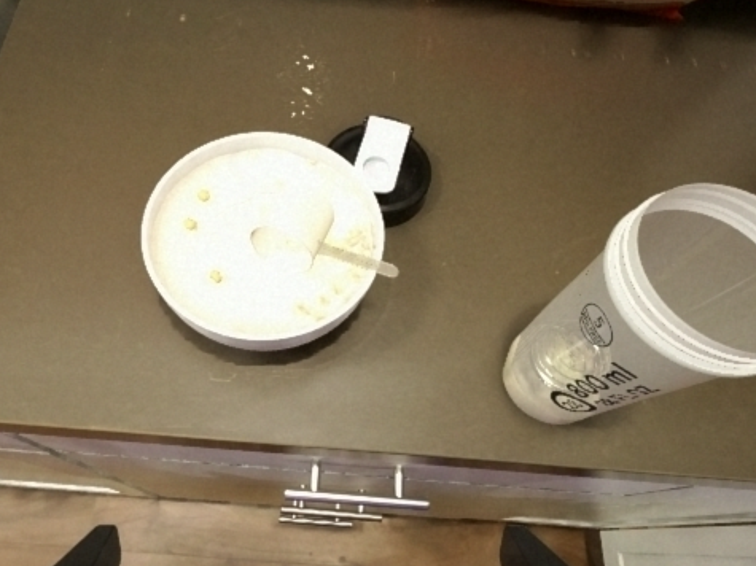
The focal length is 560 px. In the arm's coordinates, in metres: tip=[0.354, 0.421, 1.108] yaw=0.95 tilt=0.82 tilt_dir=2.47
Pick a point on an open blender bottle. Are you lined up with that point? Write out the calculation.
Open blender bottle: at (680, 251)
Where the gripper would land if it went straight down: (278, 545)
Gap right in the picture ≈ 0.217 m
Gap up in the picture ≈ 0.149 m
Picture right, in the arm's axes = (cos(yaw), sin(yaw)) = (cos(0.95), sin(0.95)) = (0.582, 0.813)
Picture up, in the arm's axes = (-sin(yaw), cos(yaw)) = (-0.813, 0.582)
Move = gap right · picture right + gap up · picture up = 0.217 · (0.582, 0.813) + 0.149 · (-0.813, 0.582) = (0.005, 0.263) m
Goal = tip + move = (0.354, 0.421) + (0.005, 0.263) = (0.359, 0.684) m
Distance to move = √(0.005² + 0.263²) = 0.263 m
Lined up (within 0.02 m)? 0.263 ≥ 0.02, so no
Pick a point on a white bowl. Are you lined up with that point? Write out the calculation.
White bowl: at (306, 148)
Where the gripper would land if it went straight down: (278, 545)
Gap right in the picture ≈ 0.011 m
Gap up in the picture ≈ 0.271 m
Picture right, in the arm's axes = (cos(yaw), sin(yaw)) = (cos(0.95), sin(0.95)) = (0.582, 0.813)
Picture up, in the arm's axes = (-sin(yaw), cos(yaw)) = (-0.813, 0.582)
Move = gap right · picture right + gap up · picture up = 0.011 · (0.582, 0.813) + 0.271 · (-0.813, 0.582) = (-0.214, 0.167) m
Goal = tip + move = (0.354, 0.421) + (-0.214, 0.167) = (0.140, 0.588) m
Distance to move = √((-0.214)² + 0.167²) = 0.271 m
Lined up (within 0.02 m)? 0.271 ≥ 0.02, so no
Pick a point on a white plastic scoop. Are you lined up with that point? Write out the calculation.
White plastic scoop: at (298, 205)
Where the gripper would land if it went straight down: (278, 545)
Gap right in the picture ≈ 0.004 m
Gap up in the picture ≈ 0.204 m
Picture right, in the arm's axes = (cos(yaw), sin(yaw)) = (cos(0.95), sin(0.95)) = (0.582, 0.813)
Picture up, in the arm's axes = (-sin(yaw), cos(yaw)) = (-0.813, 0.582)
Move = gap right · picture right + gap up · picture up = 0.004 · (0.582, 0.813) + 0.204 · (-0.813, 0.582) = (-0.164, 0.122) m
Goal = tip + move = (0.354, 0.421) + (-0.164, 0.122) = (0.190, 0.543) m
Distance to move = √((-0.164)² + 0.122²) = 0.204 m
Lined up (within 0.02 m)? 0.204 ≥ 0.02, so no
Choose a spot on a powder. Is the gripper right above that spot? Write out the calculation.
Powder: at (268, 170)
Where the gripper would land if it went straight down: (278, 545)
Gap right in the picture ≈ -0.018 m
Gap up in the picture ≈ 0.257 m
Picture right, in the arm's axes = (cos(yaw), sin(yaw)) = (cos(0.95), sin(0.95)) = (0.582, 0.813)
Picture up, in the arm's axes = (-sin(yaw), cos(yaw)) = (-0.813, 0.582)
Move = gap right · picture right + gap up · picture up = -0.018 · (0.582, 0.813) + 0.257 · (-0.813, 0.582) = (-0.219, 0.135) m
Goal = tip + move = (0.354, 0.421) + (-0.219, 0.135) = (0.135, 0.556) m
Distance to move = √((-0.219)² + 0.135²) = 0.257 m
Lined up (within 0.02 m)? 0.257 ≥ 0.02, so no
